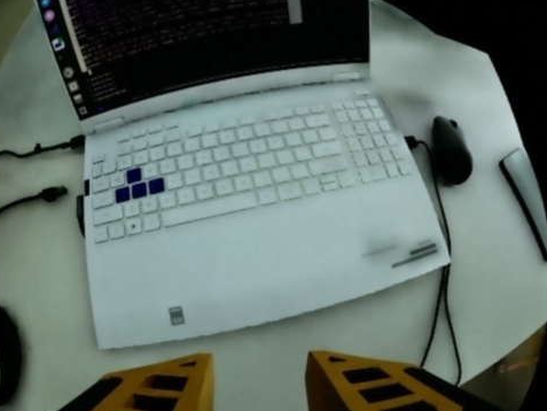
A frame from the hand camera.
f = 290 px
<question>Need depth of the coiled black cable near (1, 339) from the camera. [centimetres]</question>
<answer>Looks like 19.2 cm.</answer>
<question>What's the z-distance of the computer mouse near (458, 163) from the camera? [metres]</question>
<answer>Roughly 0.289 m from the viewpoint.</answer>
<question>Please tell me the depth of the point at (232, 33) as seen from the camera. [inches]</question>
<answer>About 10.2 in from the camera.</answer>
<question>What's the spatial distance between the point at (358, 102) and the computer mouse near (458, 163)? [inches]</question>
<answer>They're about 5.4 in apart.</answer>
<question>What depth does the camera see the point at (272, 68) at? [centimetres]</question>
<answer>Looks like 29.4 cm.</answer>
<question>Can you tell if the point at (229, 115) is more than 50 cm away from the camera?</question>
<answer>nope</answer>
